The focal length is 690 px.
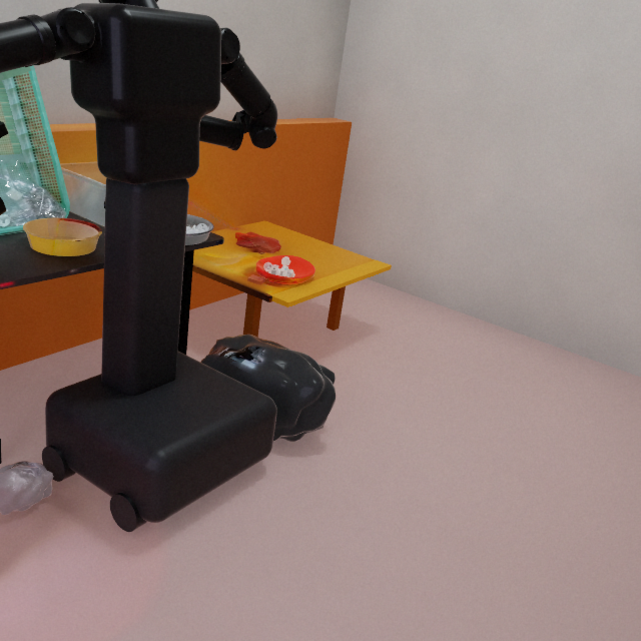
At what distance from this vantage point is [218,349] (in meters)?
2.262

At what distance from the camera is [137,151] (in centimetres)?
158.7

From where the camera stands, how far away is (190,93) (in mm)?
1632

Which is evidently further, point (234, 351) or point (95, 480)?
point (234, 351)

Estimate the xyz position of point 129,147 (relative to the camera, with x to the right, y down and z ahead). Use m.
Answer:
(-0.436, -0.395, 1.581)

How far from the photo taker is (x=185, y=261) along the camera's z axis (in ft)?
7.388

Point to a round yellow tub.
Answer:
[77,242]

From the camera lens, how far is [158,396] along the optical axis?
6.143 feet

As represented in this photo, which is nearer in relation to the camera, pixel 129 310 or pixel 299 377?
pixel 129 310

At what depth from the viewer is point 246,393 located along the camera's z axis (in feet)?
6.417

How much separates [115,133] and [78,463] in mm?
836

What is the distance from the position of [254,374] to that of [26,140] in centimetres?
99.0

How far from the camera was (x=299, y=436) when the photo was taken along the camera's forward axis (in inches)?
85.52

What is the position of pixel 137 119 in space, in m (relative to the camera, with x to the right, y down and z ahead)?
(-0.411, -0.452, 1.557)

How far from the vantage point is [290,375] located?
2115mm

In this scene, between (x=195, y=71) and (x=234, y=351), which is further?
(x=234, y=351)

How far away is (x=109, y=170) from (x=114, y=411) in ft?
1.977

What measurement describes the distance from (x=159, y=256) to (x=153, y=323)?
182 mm
